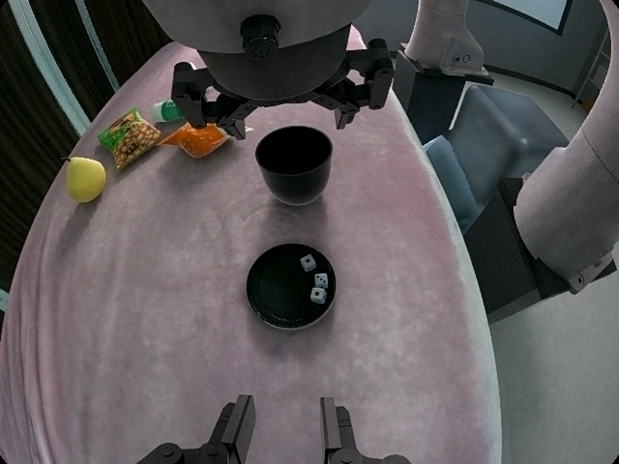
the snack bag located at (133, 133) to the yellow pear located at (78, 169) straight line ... 12 cm
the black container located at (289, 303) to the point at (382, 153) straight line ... 23 cm
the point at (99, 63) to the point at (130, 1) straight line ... 30 cm
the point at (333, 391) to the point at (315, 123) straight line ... 35 cm
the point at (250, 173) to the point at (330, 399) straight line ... 28 cm
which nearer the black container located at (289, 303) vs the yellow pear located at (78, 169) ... the black container
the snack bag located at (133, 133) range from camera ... 37 cm
